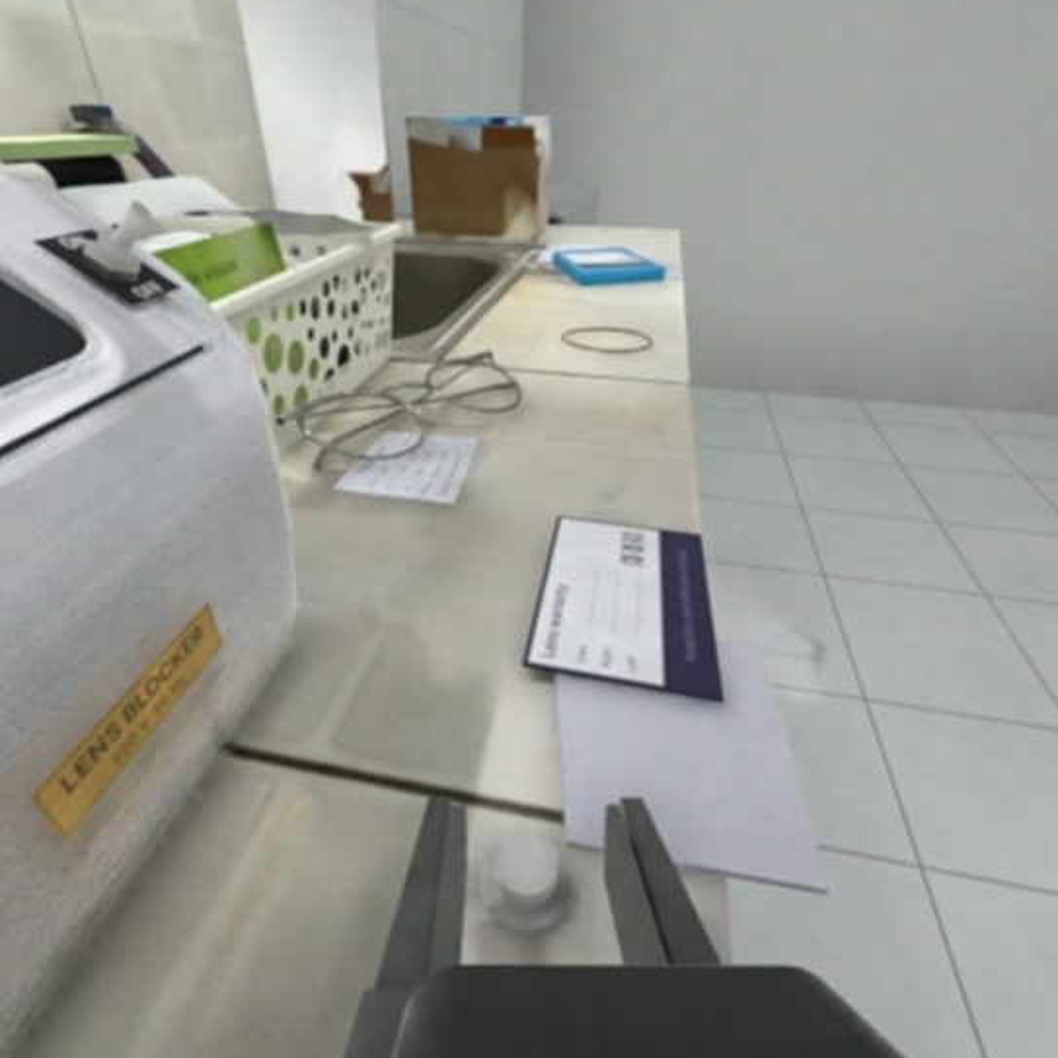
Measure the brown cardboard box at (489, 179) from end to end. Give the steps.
Physical span ≈ 17.9 cm
Edge pixels: (409, 179), (548, 179)
Apparent span = 548 − 409 = 139 px
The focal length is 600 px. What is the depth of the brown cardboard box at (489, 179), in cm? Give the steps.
Distance = focal length × physical span / apparent span = 600 × 17.9 / 139 = 77.3 cm
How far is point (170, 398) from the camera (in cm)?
11.7
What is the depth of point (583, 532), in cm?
23.5
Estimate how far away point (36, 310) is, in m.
0.131
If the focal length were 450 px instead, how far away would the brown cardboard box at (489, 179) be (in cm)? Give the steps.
Distance = focal length × physical span / apparent span = 450 × 17.9 / 139 = 57.9 cm
